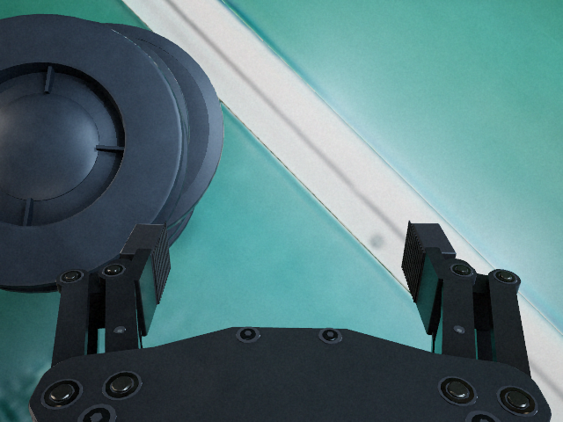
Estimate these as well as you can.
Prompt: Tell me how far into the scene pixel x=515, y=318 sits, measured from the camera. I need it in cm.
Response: 11.3

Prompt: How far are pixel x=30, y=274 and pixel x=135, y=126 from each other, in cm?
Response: 6.7

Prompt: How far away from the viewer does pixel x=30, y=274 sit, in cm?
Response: 18.6

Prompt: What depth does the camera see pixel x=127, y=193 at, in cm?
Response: 19.6

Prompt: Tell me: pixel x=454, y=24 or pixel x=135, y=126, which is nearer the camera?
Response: pixel x=135, y=126

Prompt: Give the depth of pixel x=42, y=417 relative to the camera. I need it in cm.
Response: 8.5

